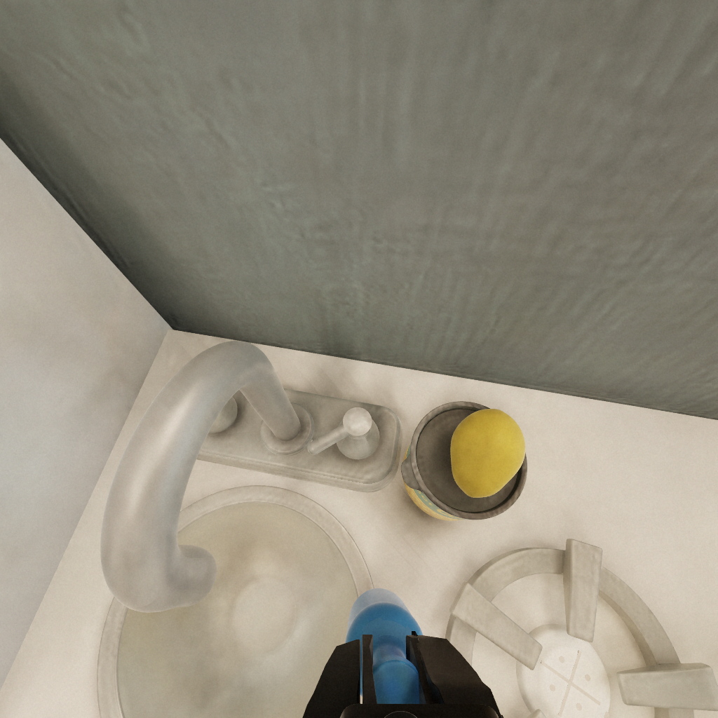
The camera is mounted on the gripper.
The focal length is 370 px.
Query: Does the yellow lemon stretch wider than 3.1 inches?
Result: No.
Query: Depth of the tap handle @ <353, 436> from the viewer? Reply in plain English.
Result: The tap handle @ <353, 436> is at a depth of 9 inches.
